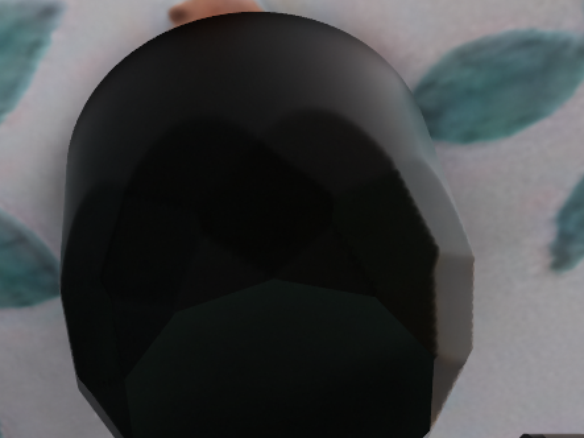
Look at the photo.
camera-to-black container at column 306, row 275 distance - 0.155 m
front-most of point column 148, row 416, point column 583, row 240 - point column 148, row 416
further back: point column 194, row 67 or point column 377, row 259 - point column 194, row 67
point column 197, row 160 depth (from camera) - 0.165 m
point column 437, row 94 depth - 0.216 m
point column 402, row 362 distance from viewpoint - 0.165 m
